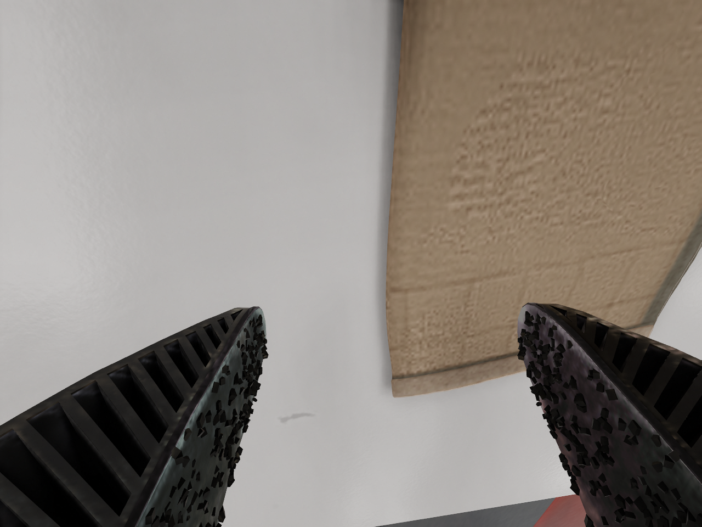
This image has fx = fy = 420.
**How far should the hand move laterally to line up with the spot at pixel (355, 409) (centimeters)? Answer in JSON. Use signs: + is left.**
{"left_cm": 0.5}

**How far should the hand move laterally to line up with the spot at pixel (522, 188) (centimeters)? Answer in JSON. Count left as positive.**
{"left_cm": -6.1}

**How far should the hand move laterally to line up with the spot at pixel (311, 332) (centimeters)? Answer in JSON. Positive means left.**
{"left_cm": 2.5}

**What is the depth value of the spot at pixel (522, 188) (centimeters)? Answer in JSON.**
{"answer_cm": 16.8}

